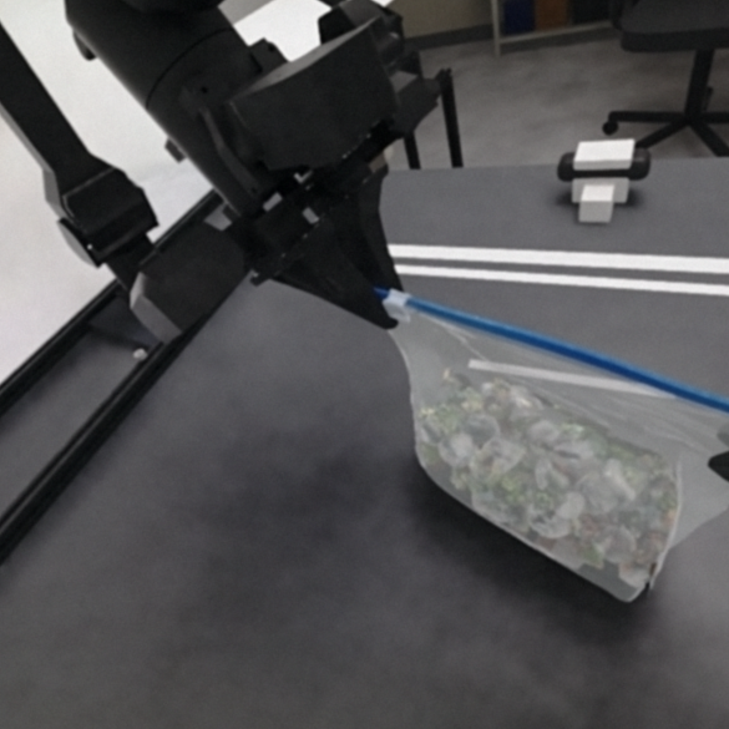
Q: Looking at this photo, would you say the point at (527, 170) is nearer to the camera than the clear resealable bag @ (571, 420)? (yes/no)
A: no
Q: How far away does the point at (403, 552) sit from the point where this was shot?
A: ~12.7 inches
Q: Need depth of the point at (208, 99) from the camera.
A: ~7.3 inches
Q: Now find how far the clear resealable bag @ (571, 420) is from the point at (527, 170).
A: ~18.3 inches
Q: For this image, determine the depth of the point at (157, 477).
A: ~16.4 inches
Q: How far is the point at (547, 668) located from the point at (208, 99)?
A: ~12.6 inches
